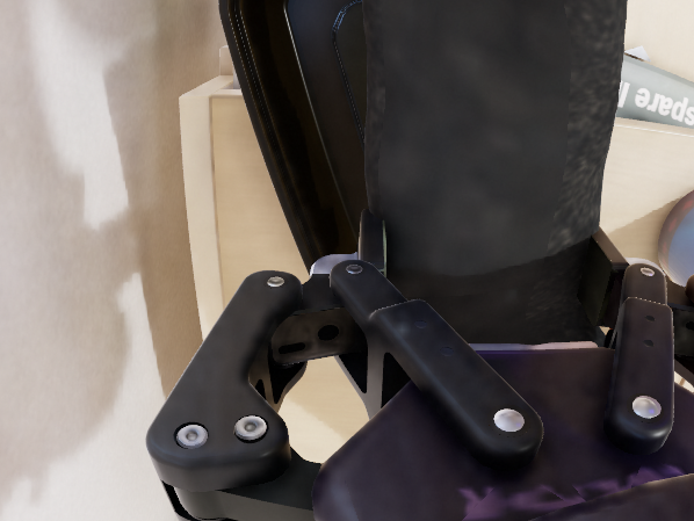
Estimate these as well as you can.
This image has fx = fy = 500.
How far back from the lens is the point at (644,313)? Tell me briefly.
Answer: 9.3 centimeters from the camera.
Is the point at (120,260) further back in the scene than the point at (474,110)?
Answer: yes
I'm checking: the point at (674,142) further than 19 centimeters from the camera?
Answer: yes
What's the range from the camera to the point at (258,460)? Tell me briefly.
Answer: Close to 7.4 centimeters.
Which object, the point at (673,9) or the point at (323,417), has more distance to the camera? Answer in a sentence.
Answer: The point at (323,417) is further.
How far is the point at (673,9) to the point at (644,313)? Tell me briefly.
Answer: Looks like 27.3 centimeters.
